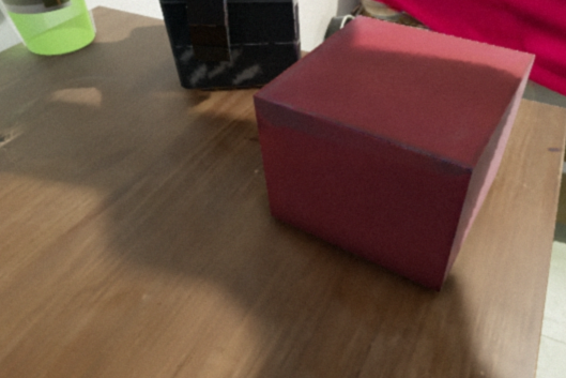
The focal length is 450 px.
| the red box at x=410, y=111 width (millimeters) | 131 |
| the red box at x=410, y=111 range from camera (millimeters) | 208 |
